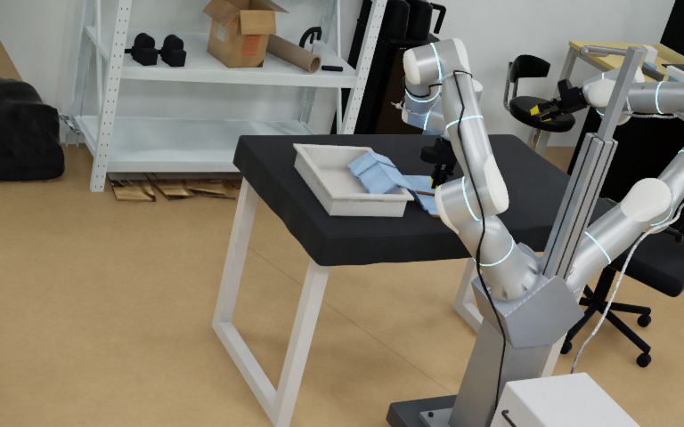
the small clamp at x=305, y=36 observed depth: 16.8 feet.
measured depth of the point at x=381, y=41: 17.3 feet.
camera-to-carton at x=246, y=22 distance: 15.4 feet.
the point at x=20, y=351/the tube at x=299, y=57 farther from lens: The tube at x=299, y=57.
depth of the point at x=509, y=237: 10.2 feet.
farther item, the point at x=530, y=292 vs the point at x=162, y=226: The point at x=162, y=226.
